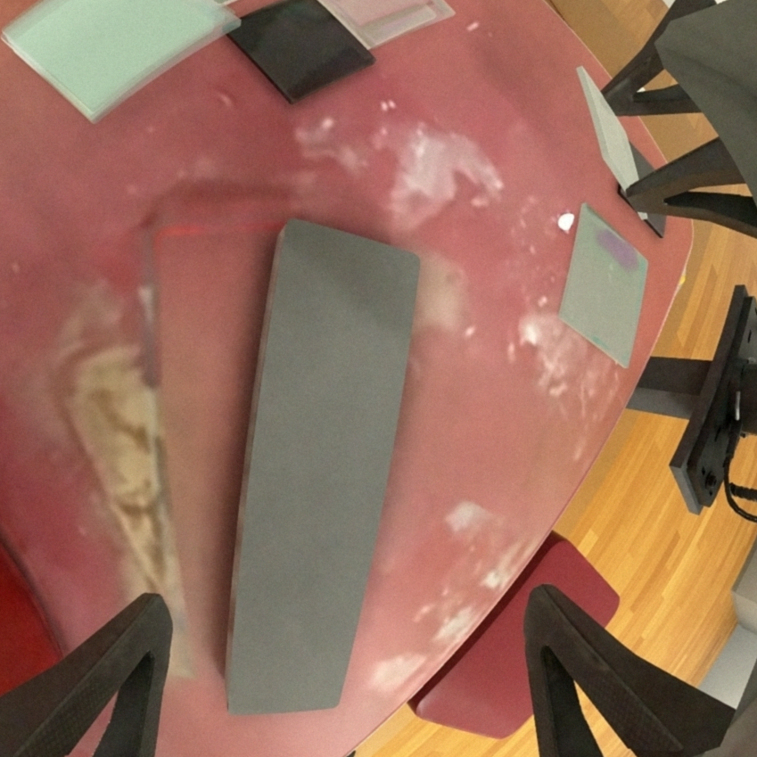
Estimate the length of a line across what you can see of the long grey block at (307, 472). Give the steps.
True size ≈ 5.4 cm
Edges: (244, 463), (386, 485)
Size in pixels = sqrt((386 - 244)^2 + (485 - 463)^2) = 144 px
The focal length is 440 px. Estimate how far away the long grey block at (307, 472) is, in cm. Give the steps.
Distance = focal length * true size / size in pixels = 440 * 5.4 / 144 = 16.5 cm
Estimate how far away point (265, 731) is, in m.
0.189
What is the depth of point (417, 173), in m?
0.173
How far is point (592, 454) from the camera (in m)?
0.220
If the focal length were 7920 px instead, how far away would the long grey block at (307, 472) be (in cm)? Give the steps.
Distance = focal length * true size / size in pixels = 7920 * 5.4 / 144 = 297.0 cm
